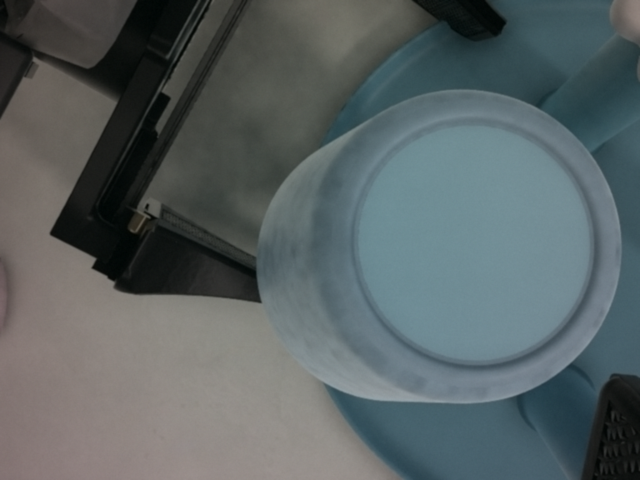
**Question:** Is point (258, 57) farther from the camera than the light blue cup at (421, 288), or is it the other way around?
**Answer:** Point (258, 57)

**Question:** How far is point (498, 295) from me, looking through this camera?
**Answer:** 12.2 cm

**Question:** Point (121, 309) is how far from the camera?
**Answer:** 27.8 cm

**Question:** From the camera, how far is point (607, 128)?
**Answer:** 19.1 cm

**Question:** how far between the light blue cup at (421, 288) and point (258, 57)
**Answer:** 17.1 cm

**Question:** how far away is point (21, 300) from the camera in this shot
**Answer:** 28.4 cm

